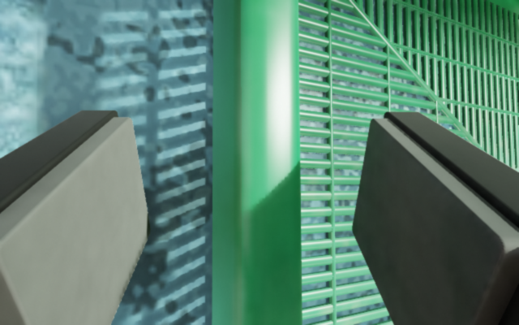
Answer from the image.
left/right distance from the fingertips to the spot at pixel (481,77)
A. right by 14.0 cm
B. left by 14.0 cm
A. right by 14.0 cm

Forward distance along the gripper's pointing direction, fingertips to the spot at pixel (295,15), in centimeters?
1.1 cm

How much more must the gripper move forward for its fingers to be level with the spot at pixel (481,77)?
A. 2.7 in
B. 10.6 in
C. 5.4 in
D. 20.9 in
C. 5.4 in

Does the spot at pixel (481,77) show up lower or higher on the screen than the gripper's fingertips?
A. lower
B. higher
B. higher

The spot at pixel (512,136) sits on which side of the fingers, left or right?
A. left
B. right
B. right

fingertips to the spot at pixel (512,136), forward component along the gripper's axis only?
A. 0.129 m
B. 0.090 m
A. 0.129 m

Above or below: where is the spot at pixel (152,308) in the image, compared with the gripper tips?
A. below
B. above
A. below

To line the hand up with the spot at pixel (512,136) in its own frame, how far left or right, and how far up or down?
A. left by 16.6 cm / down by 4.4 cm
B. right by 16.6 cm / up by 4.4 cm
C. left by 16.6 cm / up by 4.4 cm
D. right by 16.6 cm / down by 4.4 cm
D. right by 16.6 cm / down by 4.4 cm

